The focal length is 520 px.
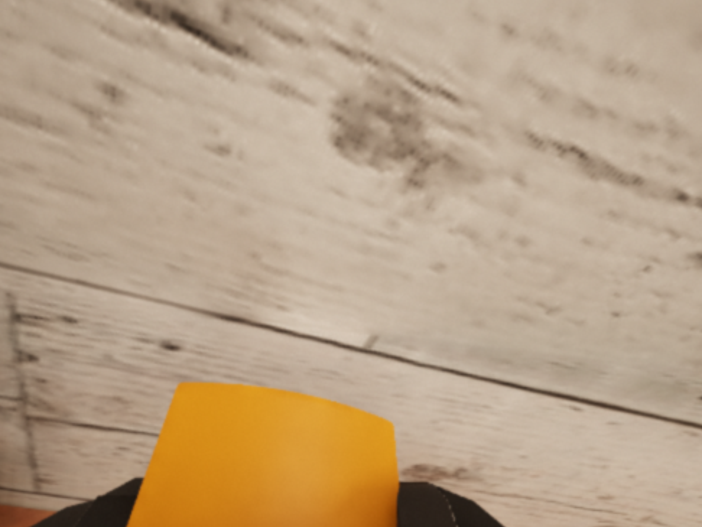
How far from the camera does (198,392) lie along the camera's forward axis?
0.244 feet

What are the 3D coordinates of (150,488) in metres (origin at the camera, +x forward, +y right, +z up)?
(0.061, -0.024, -0.028)

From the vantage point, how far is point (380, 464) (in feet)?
0.240

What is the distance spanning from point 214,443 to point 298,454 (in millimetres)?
11

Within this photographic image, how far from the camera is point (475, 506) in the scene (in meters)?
0.067

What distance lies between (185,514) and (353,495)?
0.84 inches

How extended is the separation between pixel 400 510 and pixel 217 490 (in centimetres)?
2.2

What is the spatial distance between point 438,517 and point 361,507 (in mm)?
11

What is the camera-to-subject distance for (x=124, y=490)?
0.216ft

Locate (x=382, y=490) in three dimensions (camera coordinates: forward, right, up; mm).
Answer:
(70, 4, -32)

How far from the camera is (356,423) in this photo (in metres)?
0.077

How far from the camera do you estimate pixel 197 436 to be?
0.222 ft

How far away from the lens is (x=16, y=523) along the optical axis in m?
0.160

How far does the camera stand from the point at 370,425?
0.078 m

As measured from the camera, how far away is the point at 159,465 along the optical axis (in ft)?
0.209

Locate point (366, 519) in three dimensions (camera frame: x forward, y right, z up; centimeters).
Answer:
(6.5, 0.2, -3.4)
